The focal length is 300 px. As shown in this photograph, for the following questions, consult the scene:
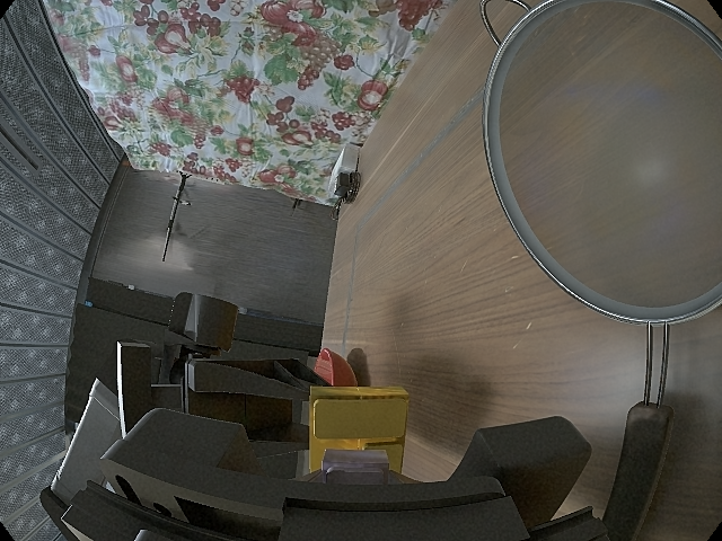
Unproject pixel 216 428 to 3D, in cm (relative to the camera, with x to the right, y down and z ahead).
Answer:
(-2.3, 2.6, 4.0)

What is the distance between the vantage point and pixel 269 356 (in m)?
1.699

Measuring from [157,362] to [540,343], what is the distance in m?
0.323

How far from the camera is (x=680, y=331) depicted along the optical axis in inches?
3.14

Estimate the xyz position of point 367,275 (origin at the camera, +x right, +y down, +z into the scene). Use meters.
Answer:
(0.011, 0.009, 0.528)

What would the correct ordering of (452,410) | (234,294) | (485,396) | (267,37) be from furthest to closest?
(234,294), (267,37), (452,410), (485,396)

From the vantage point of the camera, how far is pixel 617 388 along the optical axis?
10.7 centimetres

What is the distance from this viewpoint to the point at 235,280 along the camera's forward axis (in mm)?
1856

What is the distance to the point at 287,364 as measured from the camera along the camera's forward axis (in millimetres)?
253

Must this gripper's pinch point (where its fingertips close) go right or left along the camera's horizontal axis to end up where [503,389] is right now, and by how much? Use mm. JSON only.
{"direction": "right", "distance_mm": 105}

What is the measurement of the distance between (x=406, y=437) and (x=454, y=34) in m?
0.544

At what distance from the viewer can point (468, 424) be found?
0.210 meters

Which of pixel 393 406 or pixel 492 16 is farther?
pixel 492 16

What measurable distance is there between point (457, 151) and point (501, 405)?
0.257 m

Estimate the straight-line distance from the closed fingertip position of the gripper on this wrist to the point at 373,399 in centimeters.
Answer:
5.7

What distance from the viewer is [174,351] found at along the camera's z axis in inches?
11.32

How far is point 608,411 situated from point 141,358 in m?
0.302

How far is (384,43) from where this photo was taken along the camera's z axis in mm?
449

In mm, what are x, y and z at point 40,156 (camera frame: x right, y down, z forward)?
(-1614, -576, 819)

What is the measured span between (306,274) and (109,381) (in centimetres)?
181.0

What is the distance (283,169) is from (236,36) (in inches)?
19.61

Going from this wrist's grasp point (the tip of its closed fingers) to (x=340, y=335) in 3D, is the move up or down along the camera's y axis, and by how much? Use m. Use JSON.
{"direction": "down", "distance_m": 0.032}

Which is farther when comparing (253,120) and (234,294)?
(234,294)

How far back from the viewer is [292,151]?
83.8 cm

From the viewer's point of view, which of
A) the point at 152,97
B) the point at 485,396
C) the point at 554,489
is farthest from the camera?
the point at 152,97

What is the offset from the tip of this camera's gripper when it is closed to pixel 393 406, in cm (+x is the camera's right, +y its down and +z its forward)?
(2.4, -1.8, 4.9)

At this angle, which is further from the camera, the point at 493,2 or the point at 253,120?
the point at 253,120
